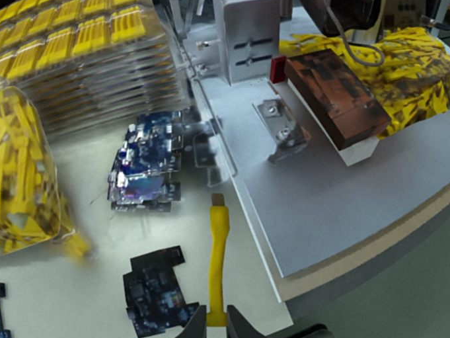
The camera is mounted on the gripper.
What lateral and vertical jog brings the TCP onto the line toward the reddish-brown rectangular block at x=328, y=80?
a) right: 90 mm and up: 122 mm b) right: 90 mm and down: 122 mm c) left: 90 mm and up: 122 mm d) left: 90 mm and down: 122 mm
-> a
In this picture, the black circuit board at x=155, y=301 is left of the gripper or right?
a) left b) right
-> a
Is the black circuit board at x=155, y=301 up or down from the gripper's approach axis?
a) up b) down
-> b
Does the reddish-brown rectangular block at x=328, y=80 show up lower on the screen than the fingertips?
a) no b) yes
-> a
